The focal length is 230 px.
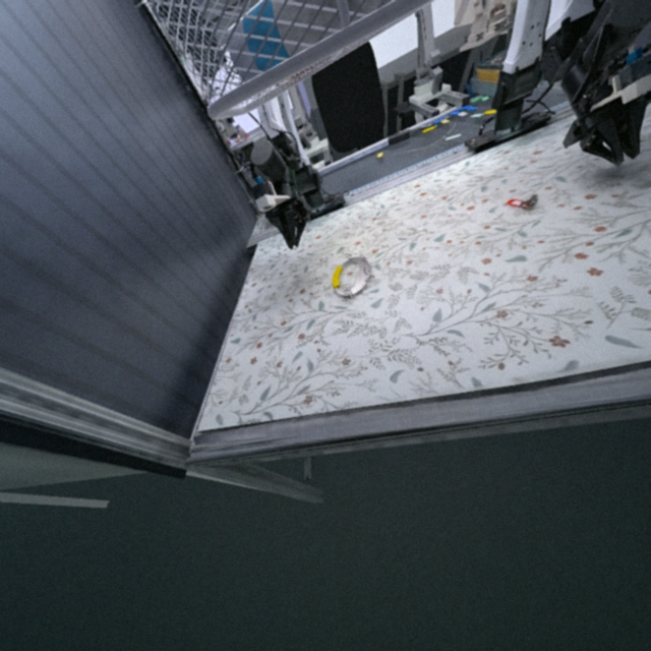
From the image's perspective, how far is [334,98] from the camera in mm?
1695

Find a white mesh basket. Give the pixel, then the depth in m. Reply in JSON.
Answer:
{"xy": [225, 102], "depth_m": 0.096}

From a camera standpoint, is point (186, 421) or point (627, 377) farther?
point (186, 421)

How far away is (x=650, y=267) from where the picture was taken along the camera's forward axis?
0.333 metres

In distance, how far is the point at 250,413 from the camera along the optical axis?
1.408 ft

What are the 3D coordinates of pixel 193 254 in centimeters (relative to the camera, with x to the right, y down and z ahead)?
(-35.4, -19.0, 62.9)

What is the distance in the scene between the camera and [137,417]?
0.416 metres

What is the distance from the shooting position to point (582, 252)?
1.264 feet

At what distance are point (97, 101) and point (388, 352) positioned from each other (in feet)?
2.506

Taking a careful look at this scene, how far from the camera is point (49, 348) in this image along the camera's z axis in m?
0.329

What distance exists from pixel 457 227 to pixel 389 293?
23.9 centimetres

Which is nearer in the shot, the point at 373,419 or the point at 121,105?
the point at 373,419

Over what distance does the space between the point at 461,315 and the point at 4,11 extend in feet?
2.857

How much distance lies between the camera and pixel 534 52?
0.554 meters

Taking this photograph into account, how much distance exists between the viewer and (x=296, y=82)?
0.159 metres

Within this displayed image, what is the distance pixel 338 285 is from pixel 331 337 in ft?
0.471

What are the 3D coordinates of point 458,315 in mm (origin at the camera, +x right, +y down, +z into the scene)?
(225, -16, 398)

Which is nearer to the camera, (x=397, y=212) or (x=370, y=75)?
(x=397, y=212)
